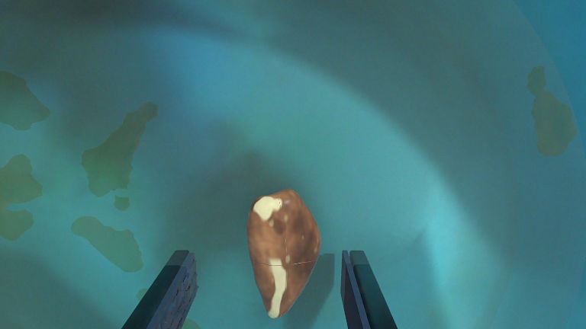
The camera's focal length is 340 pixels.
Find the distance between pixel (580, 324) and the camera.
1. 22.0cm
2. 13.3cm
2
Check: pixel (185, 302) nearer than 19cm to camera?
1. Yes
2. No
1
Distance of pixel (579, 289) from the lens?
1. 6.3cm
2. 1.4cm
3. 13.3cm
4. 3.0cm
3
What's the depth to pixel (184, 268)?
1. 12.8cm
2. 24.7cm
1
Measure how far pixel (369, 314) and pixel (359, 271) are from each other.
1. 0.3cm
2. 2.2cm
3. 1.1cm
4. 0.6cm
2
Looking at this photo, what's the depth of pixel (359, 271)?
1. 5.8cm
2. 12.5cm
2
